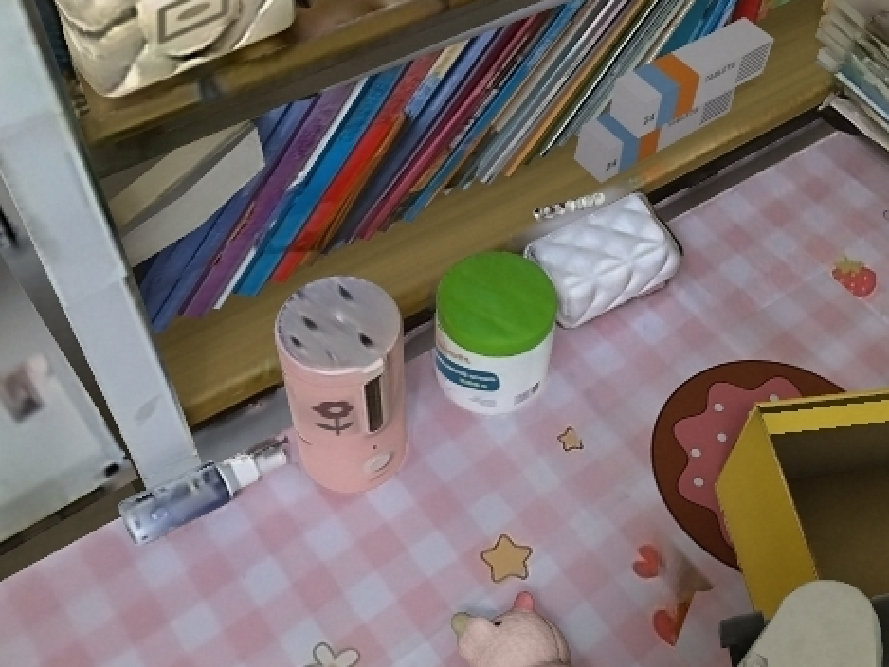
camera to the medicine carton @ (653, 93) distance pls
Answer in inches.
Answer: Looks like 33.9 inches.
Work out how far the leaning book @ (425, 93) is from the camera's viewpoint. Answer in inches.
Answer: 30.3 inches.
how wide is the medicine carton @ (653, 93), more than 5 inches? (yes/no)
Answer: no
I'd like to know the distance between the leaning book @ (425, 93) and the medicine carton @ (653, 93). Answer in inches.
Answer: Approximately 8.0 inches.
